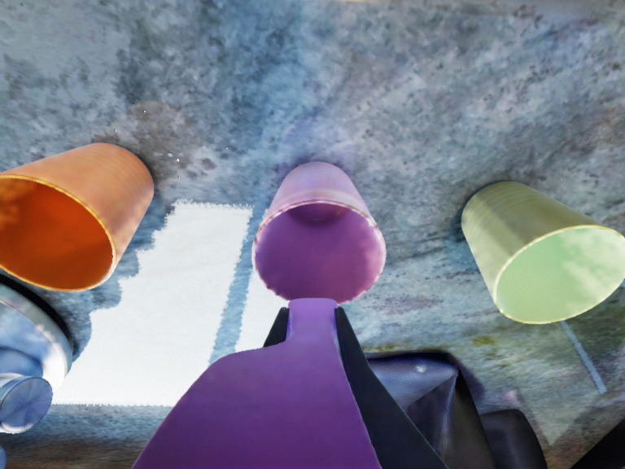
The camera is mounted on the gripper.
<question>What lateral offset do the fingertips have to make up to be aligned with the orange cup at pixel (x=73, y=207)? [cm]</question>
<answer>17.4 centimeters left</answer>
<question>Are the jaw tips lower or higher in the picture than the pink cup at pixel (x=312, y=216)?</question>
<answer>lower</answer>
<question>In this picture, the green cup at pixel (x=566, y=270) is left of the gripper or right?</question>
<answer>right</answer>
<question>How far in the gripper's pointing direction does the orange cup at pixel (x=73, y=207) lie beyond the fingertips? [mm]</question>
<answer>approx. 139 millimeters</answer>
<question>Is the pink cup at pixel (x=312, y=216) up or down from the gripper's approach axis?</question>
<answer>down</answer>
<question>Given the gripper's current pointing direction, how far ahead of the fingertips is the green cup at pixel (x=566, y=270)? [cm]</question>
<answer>approx. 11.3 centimeters</answer>
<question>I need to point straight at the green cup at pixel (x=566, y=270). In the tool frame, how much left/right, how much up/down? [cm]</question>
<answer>17.6 centimeters right / 4.0 centimeters down</answer>
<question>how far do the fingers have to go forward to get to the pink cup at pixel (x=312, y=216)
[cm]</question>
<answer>approx. 16.4 centimeters</answer>
